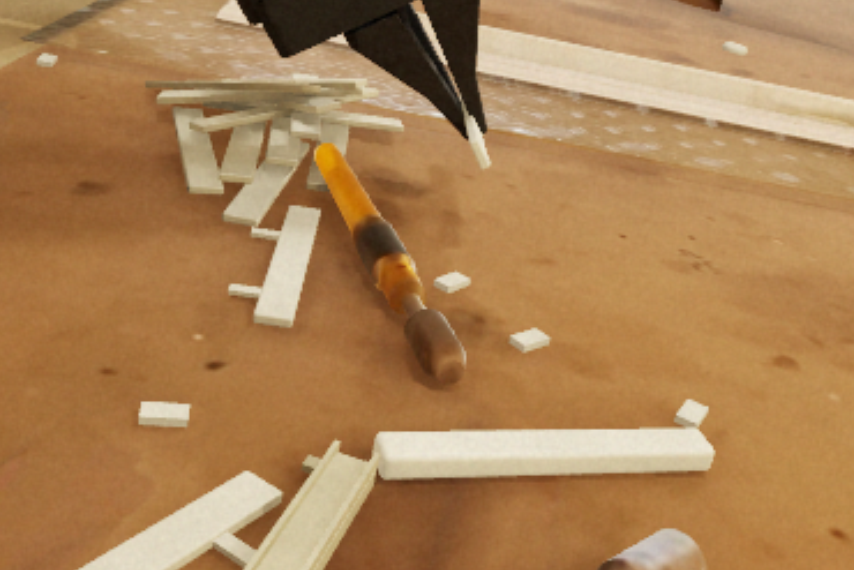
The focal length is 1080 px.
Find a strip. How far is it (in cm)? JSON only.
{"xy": [340, 86], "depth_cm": 46.0}
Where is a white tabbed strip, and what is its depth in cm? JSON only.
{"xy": [296, 222], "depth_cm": 38.2}
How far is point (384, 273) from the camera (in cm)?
34.7
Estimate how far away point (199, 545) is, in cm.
22.5
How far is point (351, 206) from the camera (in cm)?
39.0
